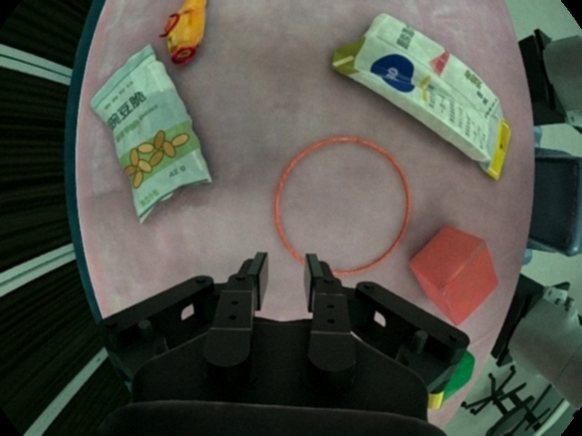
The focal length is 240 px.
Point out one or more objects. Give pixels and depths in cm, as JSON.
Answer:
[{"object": "orange ring", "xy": [405, 225], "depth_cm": 23.8}, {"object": "light green snack bag", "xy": [133, 94], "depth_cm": 19.4}, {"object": "yellow rubber chicken", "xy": [183, 30], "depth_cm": 17.2}, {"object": "reddish block", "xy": [463, 272], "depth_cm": 17.7}]

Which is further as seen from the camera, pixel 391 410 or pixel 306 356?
pixel 306 356

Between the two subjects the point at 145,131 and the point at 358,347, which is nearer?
the point at 358,347

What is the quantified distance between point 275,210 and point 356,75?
157 mm

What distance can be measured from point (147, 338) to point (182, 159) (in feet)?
0.605

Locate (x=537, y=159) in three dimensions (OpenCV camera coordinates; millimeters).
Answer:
(558, -133, 320)

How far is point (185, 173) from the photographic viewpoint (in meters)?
0.214

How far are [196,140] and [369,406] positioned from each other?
243 mm

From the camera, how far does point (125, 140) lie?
198 millimetres

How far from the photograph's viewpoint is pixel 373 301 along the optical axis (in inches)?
3.62

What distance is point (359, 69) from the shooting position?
0.657 ft

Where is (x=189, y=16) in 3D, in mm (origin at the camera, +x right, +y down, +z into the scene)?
(-105, -209, 170)

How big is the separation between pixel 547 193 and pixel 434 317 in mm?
553

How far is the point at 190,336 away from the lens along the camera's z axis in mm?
90

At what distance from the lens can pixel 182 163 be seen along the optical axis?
21.2 cm

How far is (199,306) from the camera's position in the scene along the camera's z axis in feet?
0.327

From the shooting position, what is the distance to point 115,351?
0.057 m

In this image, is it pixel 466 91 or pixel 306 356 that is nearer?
pixel 306 356
